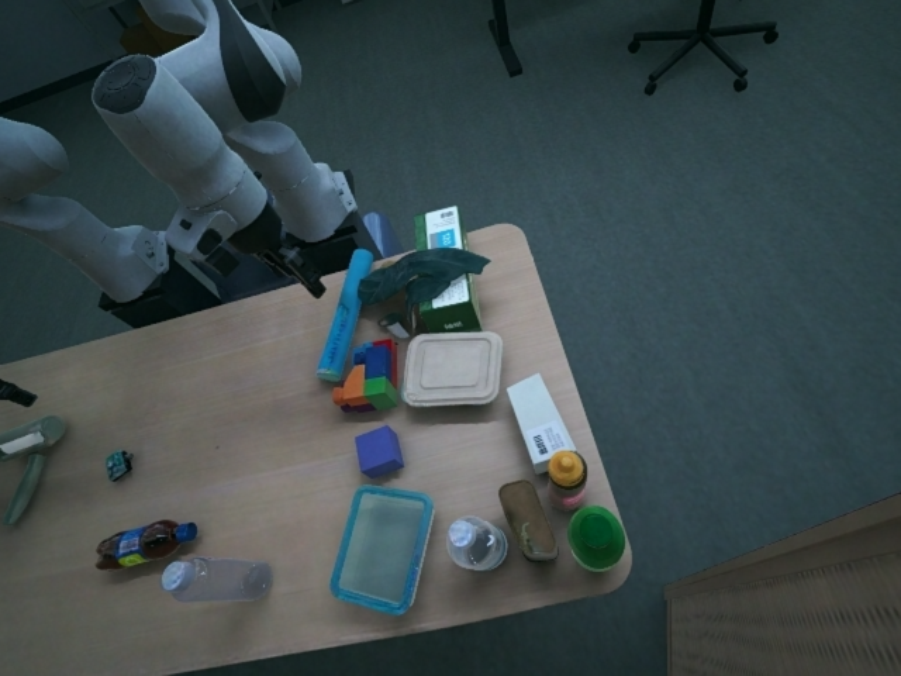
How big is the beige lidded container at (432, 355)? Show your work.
Real size ≈ 16.4 cm
Edges: (404, 370), (500, 367)
Size in pixels = √((500 − 404)² + (370 − 367)²) = 96 px
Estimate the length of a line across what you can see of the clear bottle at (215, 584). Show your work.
Real size ≈ 5.6 cm
Edges: (215, 557), (215, 601)
Size in pixels = 601 − 557 = 44 px
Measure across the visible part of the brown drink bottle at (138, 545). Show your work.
Real size ≈ 12.6 cm
Edges: (98, 557), (175, 535)
Size in pixels = √((175 − 98)² + (557 − 535)²) = 80 px
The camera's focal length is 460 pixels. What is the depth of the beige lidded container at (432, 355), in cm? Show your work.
Distance = focal length × real size ÷ size in pixels = 460 × 16.4 ÷ 96 = 78.6 cm
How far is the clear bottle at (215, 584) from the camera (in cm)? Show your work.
Distance = focal length × real size ÷ size in pixels = 460 × 5.6 ÷ 44 = 58.5 cm
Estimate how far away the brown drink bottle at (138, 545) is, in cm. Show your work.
Distance = focal length × real size ÷ size in pixels = 460 × 12.6 ÷ 80 = 72.5 cm
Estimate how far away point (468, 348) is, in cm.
78.0
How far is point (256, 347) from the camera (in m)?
0.967
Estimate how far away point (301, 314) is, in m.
0.982
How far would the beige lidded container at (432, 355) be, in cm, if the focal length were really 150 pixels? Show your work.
Distance = focal length × real size ÷ size in pixels = 150 × 16.4 ÷ 96 = 25.6 cm
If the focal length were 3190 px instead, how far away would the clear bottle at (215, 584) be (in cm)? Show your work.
Distance = focal length × real size ÷ size in pixels = 3190 × 5.6 ÷ 44 = 406.0 cm
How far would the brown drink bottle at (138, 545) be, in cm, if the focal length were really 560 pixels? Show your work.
Distance = focal length × real size ÷ size in pixels = 560 × 12.6 ÷ 80 = 88.2 cm
